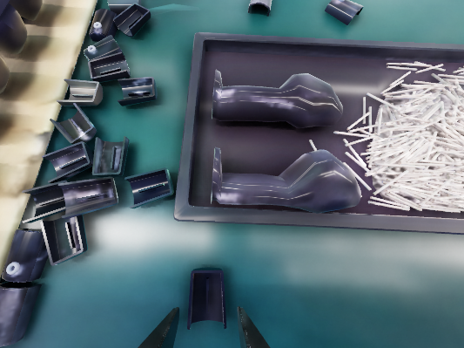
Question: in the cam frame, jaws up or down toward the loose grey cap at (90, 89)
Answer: Up

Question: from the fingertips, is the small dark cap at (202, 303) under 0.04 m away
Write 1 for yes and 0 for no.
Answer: 1

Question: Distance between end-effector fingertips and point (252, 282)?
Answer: 0.035 m

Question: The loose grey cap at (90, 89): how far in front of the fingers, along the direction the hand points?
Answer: 0.047 m

